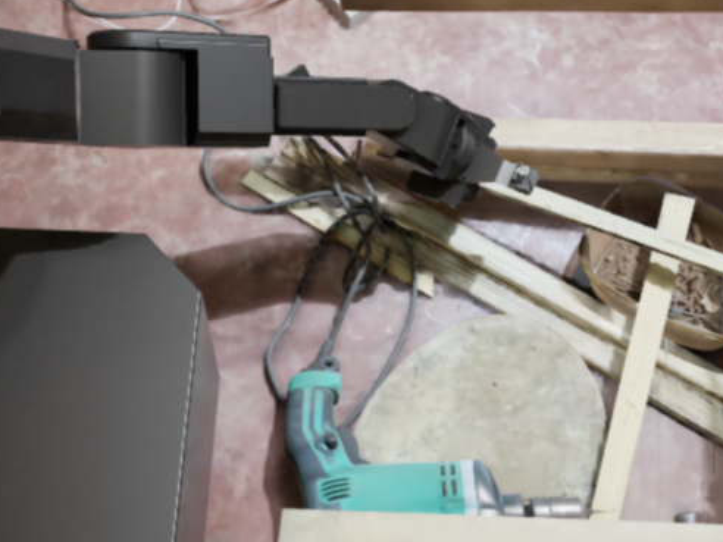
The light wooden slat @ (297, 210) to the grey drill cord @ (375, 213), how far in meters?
about 0.10 m
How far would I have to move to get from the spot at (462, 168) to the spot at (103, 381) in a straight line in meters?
about 0.45 m
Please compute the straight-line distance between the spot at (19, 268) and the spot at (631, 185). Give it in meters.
about 0.69 m
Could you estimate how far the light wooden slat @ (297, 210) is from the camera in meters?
about 1.80 m
